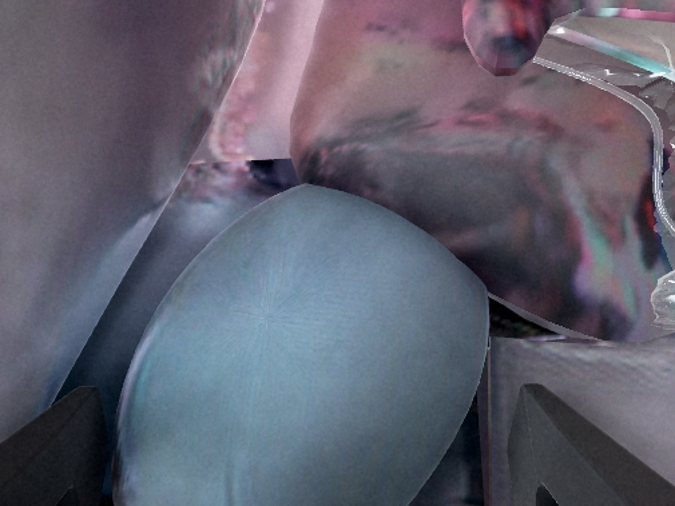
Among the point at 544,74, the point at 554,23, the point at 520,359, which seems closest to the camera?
the point at 554,23

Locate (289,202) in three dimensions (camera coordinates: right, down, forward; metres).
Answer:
(-0.008, -0.008, 0.119)

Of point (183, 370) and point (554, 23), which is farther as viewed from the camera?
point (183, 370)

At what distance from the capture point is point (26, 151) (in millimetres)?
86

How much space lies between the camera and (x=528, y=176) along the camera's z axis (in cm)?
10.1

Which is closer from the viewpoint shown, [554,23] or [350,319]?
[554,23]

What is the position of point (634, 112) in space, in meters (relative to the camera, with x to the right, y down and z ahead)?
(0.040, -0.019, 0.102)

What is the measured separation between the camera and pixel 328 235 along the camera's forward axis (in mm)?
113

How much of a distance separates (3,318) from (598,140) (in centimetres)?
8.2

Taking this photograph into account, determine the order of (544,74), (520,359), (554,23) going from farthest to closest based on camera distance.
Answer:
(520,359) → (544,74) → (554,23)

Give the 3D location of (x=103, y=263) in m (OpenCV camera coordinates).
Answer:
(-0.035, 0.002, 0.107)

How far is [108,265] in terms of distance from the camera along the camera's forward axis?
0.357ft

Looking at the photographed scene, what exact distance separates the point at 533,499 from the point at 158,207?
0.069m

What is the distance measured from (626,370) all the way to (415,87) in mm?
58

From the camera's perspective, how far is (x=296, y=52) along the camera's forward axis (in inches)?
5.67

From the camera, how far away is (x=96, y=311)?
11.2cm

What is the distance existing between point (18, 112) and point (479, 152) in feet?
0.197

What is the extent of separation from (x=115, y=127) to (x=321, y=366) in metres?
0.043

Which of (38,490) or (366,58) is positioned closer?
(38,490)

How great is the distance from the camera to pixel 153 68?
3.81 inches

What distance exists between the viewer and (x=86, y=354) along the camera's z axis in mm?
122

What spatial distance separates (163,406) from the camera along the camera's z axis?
0.105 meters

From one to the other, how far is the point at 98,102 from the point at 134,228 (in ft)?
0.076
